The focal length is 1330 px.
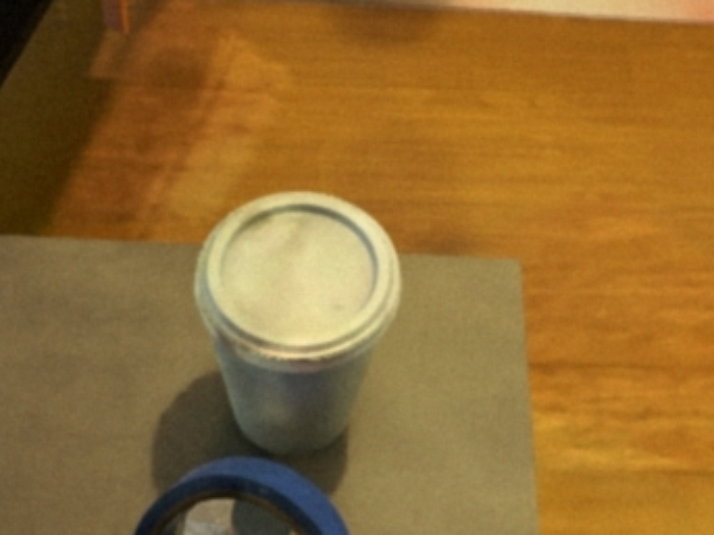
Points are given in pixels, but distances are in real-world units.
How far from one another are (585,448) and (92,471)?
3.134 feet

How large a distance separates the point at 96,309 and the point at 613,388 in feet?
3.195

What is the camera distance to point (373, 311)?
1.785 feet

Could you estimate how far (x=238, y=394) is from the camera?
592 mm

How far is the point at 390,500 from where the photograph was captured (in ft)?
2.055

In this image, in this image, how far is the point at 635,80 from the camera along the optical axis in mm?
1812

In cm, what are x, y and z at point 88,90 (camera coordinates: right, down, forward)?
(-34.6, -22.8, 173.2)

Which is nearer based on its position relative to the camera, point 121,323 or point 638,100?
point 121,323

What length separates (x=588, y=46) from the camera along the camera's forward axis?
1841mm

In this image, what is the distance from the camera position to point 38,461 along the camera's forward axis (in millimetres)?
626

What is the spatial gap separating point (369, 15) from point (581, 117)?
329 millimetres

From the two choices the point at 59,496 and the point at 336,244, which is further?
the point at 59,496

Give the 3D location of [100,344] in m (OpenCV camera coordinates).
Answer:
(-0.126, 0.038, 0.662)

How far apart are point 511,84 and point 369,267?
1.271 m

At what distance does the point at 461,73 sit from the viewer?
1795 mm

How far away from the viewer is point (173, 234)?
1.617m

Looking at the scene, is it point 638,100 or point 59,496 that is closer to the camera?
point 59,496
